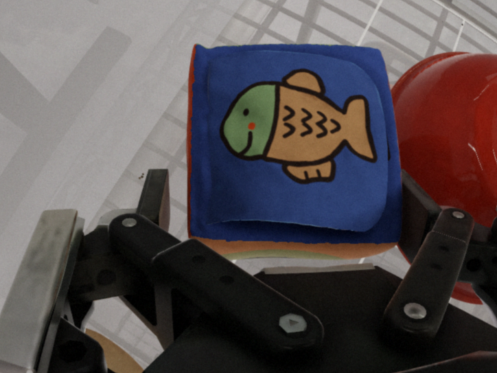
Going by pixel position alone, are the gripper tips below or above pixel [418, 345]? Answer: above
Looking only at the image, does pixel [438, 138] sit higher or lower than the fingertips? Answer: higher
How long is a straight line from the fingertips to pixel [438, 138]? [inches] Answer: 3.4 inches
